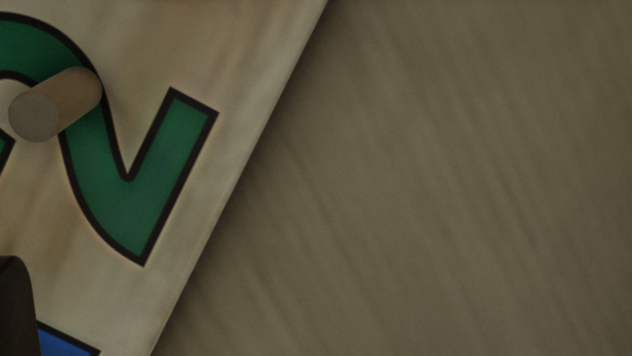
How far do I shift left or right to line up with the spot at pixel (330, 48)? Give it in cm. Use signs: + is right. -0.8
